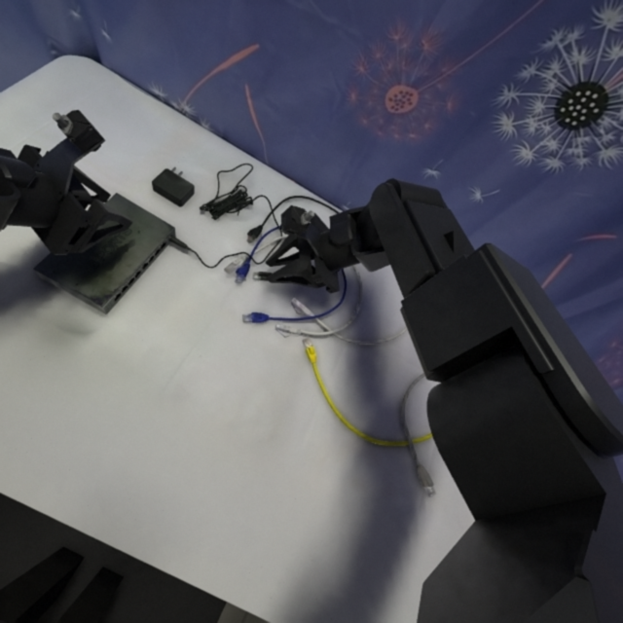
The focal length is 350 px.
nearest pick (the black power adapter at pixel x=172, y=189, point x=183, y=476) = point x=183, y=476
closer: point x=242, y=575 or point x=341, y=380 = point x=242, y=575
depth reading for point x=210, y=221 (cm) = 57.8
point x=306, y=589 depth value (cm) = 42.9
